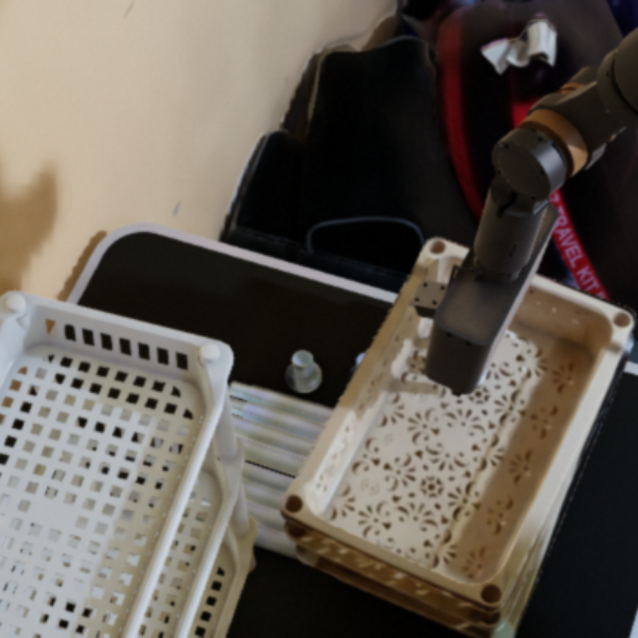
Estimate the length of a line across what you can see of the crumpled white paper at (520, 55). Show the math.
Physical span ≈ 9.1 cm
Endpoints: (496, 70), (558, 34)
Span in pixels = sqrt((558 - 496)^2 + (70 - 34)^2) = 72 px
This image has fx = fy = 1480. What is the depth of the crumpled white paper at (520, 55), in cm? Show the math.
Depth = focal length * physical span / span in pixels = 1480 * 9.1 / 72 = 187.1 cm
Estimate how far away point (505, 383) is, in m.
1.28
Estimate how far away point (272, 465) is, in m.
1.33
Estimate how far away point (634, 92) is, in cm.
90.4
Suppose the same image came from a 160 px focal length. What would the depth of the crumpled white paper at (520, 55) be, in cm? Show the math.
Depth = focal length * physical span / span in pixels = 160 * 9.1 / 72 = 20.2 cm
